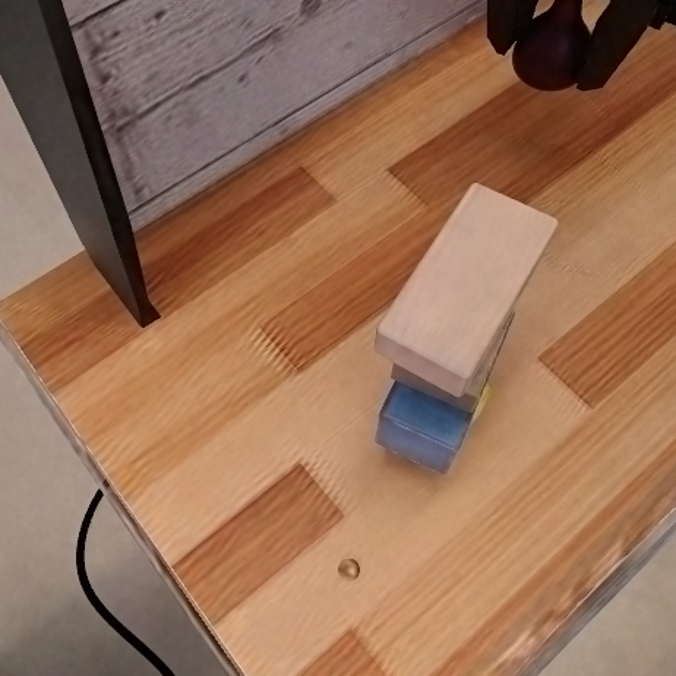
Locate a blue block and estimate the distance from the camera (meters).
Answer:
(435, 427), 0.262 meters

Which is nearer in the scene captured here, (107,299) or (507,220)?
(507,220)

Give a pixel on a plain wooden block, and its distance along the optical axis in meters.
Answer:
(487, 231), 0.227 meters

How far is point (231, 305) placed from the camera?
1.148 ft

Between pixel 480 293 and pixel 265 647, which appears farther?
pixel 265 647

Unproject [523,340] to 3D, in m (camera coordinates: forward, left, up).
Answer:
(0.345, -0.082, -0.001)

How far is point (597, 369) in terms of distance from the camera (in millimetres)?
339

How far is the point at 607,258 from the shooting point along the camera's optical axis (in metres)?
0.37

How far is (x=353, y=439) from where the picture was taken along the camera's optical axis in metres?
0.32

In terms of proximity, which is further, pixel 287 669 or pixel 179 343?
pixel 179 343

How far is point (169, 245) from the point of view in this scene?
0.36m

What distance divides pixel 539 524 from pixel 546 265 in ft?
0.40

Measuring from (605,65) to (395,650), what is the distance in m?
0.24

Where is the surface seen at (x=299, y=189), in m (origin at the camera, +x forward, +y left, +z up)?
(0.381, 0.020, 0.075)

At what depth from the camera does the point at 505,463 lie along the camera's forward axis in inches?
12.54

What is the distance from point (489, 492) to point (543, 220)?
12.8cm

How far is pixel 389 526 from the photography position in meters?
0.31

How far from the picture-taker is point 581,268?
1.190ft

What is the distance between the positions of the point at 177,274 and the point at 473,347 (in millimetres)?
189
